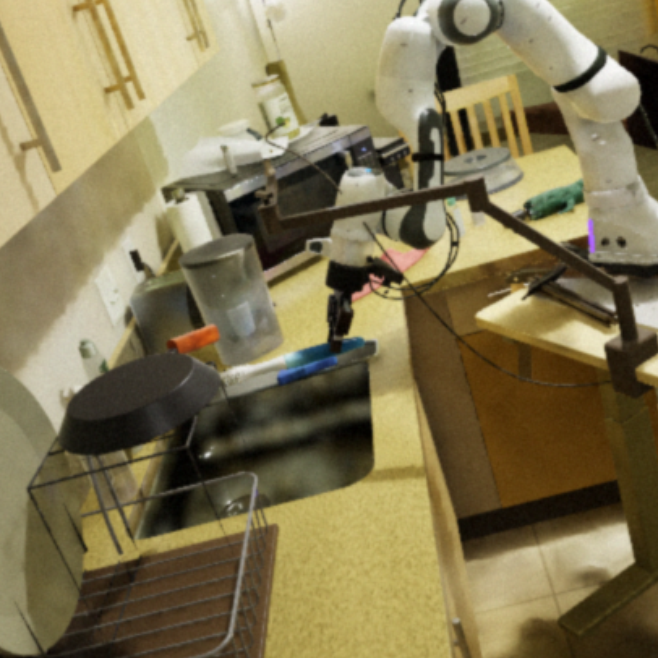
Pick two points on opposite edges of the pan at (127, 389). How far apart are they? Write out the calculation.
Real size ≈ 21.4 cm
Edge pixels: (58, 442), (207, 366)
Apparent size = sqrt((207 - 58)^2 + (442 - 366)^2) = 167 px
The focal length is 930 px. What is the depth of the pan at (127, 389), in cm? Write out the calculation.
Distance = focal length * real size / apparent size = 930 * 21.4 / 167 = 119.2 cm
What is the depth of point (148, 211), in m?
2.667
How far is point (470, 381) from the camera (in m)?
2.411
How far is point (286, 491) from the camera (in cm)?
185.0
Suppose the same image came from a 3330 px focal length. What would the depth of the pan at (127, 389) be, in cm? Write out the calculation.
Distance = focal length * real size / apparent size = 3330 * 21.4 / 167 = 426.7 cm
